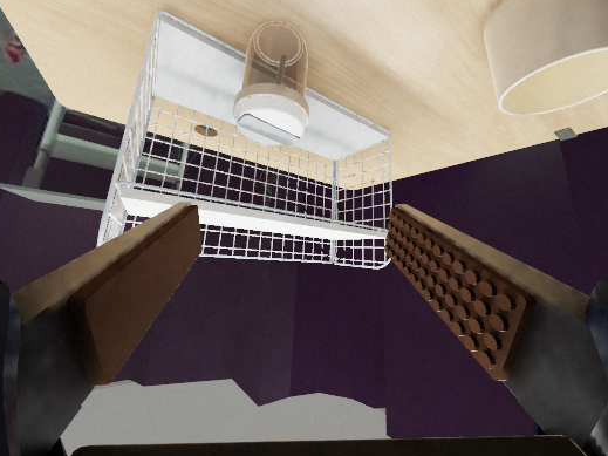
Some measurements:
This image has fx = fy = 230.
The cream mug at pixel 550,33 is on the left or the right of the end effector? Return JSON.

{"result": "right"}

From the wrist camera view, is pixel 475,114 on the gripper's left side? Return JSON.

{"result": false}

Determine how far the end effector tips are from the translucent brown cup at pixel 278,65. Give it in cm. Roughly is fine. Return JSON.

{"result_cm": 18}

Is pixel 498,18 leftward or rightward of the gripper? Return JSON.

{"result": "right"}

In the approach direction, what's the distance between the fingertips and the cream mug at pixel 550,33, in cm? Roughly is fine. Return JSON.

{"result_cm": 10}

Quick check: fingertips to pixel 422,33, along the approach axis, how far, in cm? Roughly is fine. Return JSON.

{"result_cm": 19}

